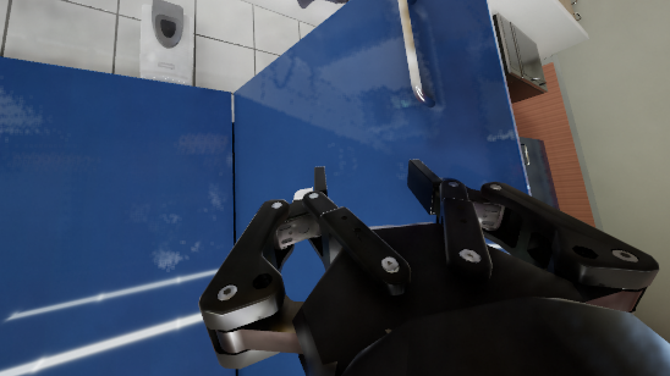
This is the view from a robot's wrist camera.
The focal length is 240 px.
Input: Range to the dispenser near column 164, row 20 (millimeters)? Digits only.
Output: 676
Input: Actual length of the dispenser near column 164, row 20, please. Use millimeters. Digits only.
Output: 142
